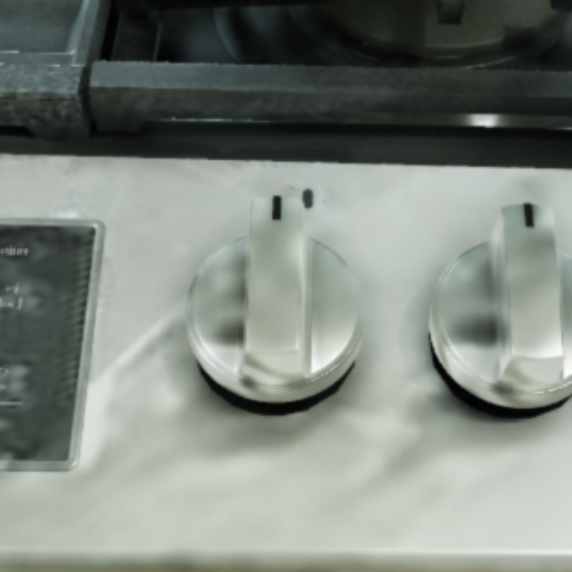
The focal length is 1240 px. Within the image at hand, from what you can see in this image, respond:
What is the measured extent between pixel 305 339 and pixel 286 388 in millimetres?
15

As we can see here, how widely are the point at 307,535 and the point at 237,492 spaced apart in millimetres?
24

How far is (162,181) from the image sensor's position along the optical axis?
1.347ft

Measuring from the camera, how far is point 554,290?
342mm

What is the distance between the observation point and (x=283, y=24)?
50.9 centimetres

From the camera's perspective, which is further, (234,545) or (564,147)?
(564,147)

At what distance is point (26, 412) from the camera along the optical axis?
1.223 feet

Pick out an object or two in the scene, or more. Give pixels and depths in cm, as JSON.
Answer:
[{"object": "cast iron grate", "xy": [172, 85], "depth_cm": 41.1}]

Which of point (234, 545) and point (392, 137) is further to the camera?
point (392, 137)

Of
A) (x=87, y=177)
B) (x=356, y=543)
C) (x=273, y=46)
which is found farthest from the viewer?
(x=273, y=46)

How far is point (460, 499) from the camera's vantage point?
359 mm

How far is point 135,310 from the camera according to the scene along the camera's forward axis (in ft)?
1.274

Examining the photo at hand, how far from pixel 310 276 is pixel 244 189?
55 mm

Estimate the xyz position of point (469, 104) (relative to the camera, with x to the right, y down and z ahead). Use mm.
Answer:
(61, -61, 412)

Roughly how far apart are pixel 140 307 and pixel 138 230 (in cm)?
2.8

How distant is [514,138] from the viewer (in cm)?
42.9

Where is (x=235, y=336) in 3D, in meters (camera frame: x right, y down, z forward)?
(-0.014, 0.014, 0.358)

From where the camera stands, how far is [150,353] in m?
0.382
